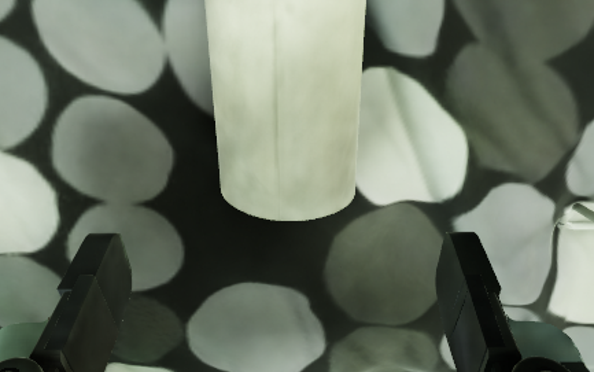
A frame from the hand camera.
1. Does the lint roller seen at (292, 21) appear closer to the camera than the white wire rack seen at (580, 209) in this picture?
Yes.
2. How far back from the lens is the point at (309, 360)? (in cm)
The depth is 32.2 centimeters.
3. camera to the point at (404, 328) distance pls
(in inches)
About 12.6 inches.
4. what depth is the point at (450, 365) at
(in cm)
The point at (450, 365) sits about 35.4 centimeters away.
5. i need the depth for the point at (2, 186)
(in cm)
Depth: 23.2 centimeters.
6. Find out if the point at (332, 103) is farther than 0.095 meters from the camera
Yes.
